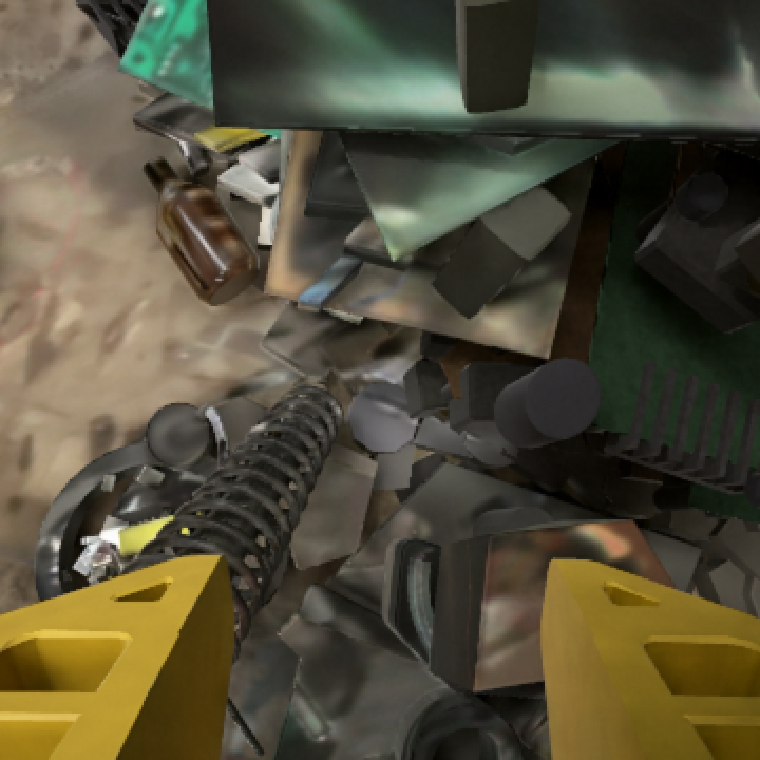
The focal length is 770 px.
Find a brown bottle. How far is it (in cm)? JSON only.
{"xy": [191, 239], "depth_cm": 29.5}
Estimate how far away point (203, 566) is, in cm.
8.5
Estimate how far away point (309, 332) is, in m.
0.316
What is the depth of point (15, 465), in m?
0.296
